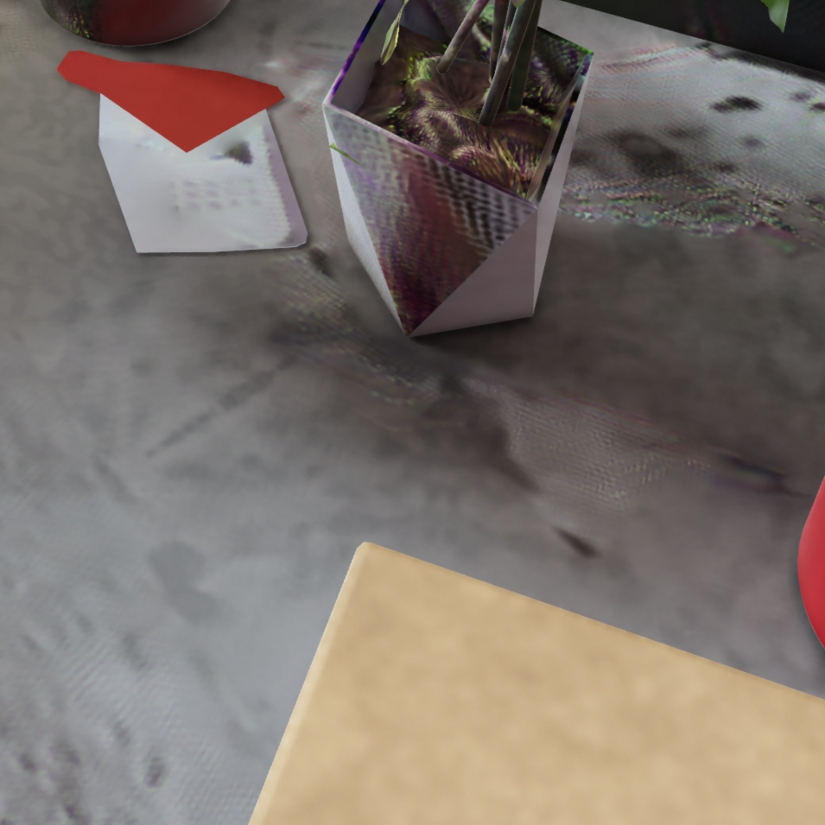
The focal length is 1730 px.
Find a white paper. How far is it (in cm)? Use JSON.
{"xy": [170, 193], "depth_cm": 135.7}
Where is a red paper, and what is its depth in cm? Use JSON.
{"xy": [177, 106], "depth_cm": 141.8}
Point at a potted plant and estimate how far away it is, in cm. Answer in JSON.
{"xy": [439, 245], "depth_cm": 117.6}
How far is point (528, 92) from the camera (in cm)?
121.2
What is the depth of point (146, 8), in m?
1.418
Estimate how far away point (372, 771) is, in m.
0.726
